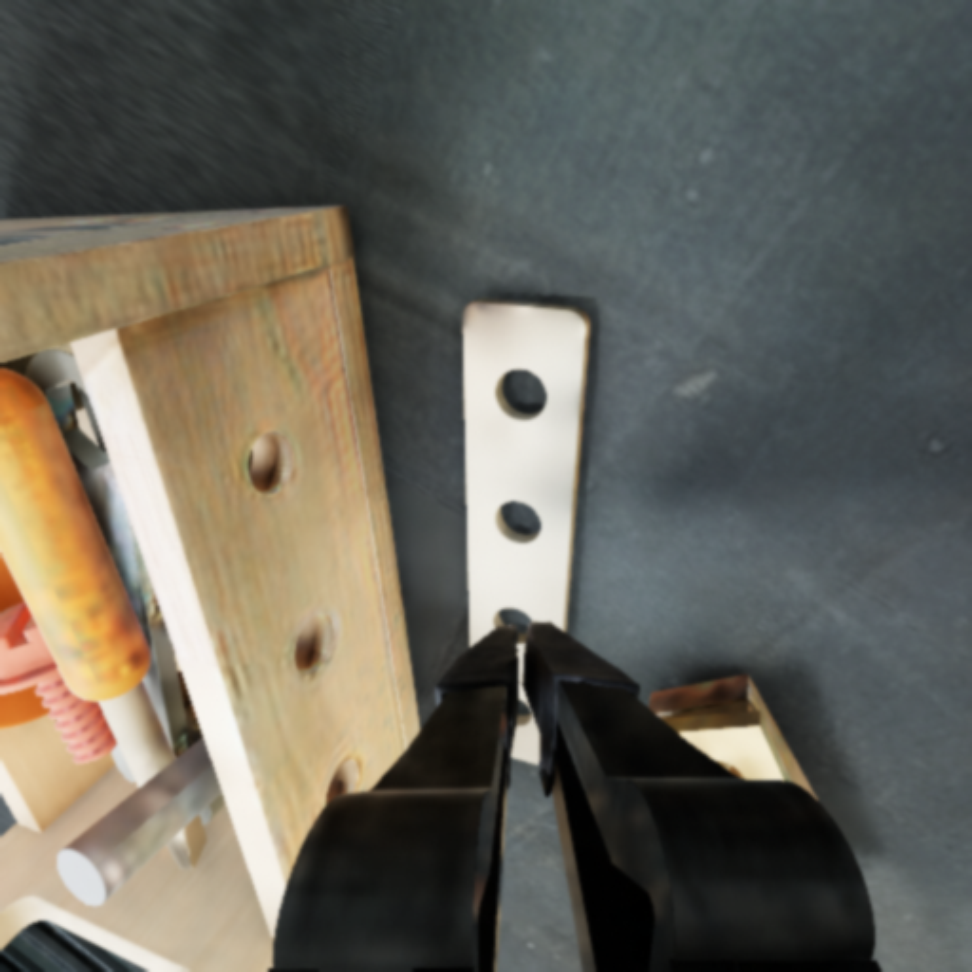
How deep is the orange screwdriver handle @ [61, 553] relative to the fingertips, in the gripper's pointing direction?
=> Estimated 13 mm.
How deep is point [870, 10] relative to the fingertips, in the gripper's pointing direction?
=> Estimated 10 mm.
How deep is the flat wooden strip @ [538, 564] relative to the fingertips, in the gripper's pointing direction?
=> Estimated 41 mm.
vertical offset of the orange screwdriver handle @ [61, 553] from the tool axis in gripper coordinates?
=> Move 18 mm up.
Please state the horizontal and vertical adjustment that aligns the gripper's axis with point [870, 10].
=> It's 58 mm right and 121 mm up.
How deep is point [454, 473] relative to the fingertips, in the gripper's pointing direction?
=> Estimated 53 mm.
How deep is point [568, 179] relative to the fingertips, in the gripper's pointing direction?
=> Estimated 31 mm.
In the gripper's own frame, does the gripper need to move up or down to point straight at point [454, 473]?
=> Move up.
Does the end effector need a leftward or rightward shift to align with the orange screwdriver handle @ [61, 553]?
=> Left, that's it.
